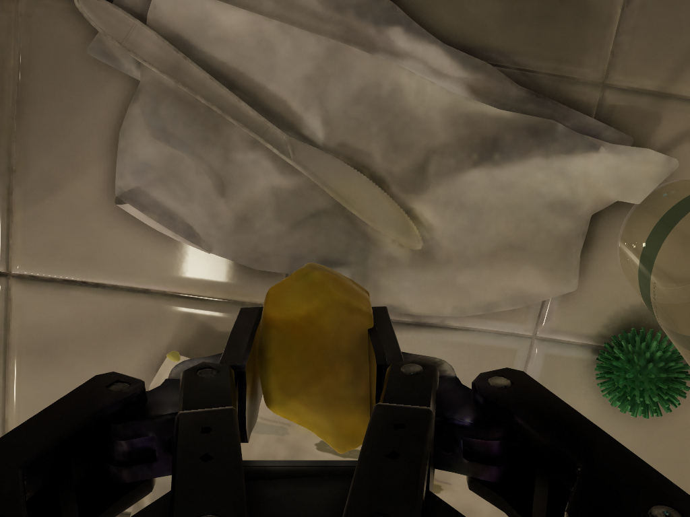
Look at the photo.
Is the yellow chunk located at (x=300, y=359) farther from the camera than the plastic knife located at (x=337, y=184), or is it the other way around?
the plastic knife
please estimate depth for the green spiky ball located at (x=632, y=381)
0.299 m
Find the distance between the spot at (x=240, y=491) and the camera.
0.118 m
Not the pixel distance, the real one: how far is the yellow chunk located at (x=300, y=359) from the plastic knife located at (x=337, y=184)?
0.114 m
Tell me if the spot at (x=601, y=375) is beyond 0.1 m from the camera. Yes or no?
yes
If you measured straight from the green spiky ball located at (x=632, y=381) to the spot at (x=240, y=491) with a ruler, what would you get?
0.226 m
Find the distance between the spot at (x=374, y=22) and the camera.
0.263 m
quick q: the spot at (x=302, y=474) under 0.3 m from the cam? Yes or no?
yes
